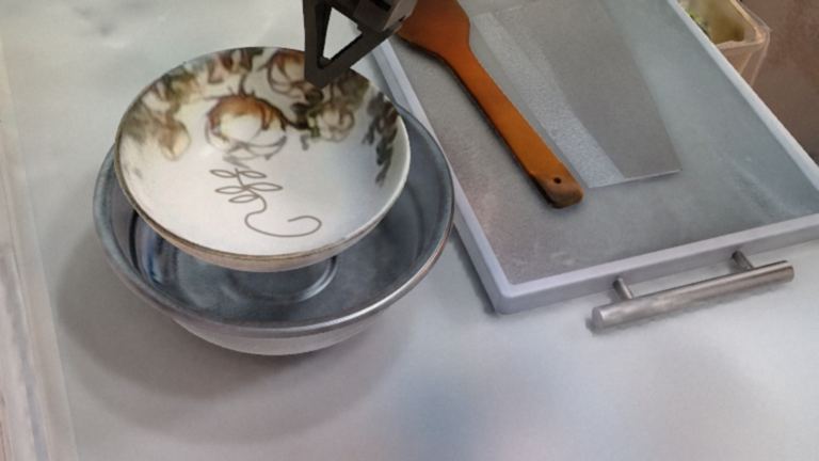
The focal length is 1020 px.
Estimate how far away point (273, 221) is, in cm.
65.0
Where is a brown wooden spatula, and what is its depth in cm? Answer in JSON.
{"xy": [445, 32], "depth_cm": 83.3}
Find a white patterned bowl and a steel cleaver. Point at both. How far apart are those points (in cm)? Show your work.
White patterned bowl: pixel (202, 174), depth ≈ 66.7 cm
Steel cleaver: pixel (580, 48), depth ≈ 83.5 cm
Difference in the image plane ≈ 29.9 cm
Depth difference = 83.5 − 66.7 = 16.8 cm
Straight-line distance = √(difference in the image plane² + depth difference²) = √(29.9² + 16.8²) = 34.3 cm
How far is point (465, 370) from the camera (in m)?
0.657
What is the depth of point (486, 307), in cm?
69.1
